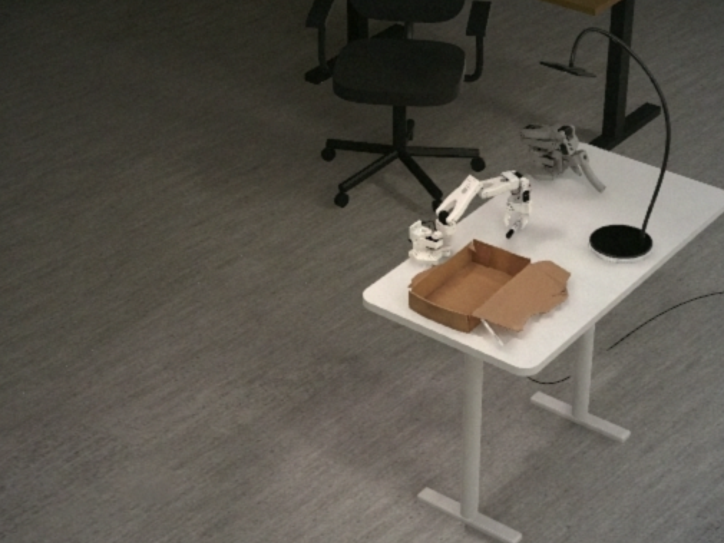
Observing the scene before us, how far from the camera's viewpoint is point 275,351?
218.33 inches

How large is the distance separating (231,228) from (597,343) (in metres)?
1.465

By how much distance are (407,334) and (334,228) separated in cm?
73.3

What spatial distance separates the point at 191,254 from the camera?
19.887ft

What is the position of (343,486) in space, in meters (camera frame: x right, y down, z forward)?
(-0.055, 0.633, 4.964)

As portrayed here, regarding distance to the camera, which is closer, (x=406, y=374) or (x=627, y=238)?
(x=627, y=238)

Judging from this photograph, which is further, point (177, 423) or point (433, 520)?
point (177, 423)

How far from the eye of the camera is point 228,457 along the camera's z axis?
5082mm

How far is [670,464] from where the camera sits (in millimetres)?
5033

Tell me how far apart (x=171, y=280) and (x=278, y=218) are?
0.551 meters

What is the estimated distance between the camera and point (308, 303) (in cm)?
578.8

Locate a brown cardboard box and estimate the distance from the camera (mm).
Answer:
(532, 288), 4421 mm

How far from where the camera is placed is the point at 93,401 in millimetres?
5324

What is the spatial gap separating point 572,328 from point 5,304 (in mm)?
2295

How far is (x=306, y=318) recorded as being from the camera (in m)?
5.706

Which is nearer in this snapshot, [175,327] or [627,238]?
[627,238]

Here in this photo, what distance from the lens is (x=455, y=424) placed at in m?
5.207

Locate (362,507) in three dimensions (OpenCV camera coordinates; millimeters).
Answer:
(0, 685, 4882)
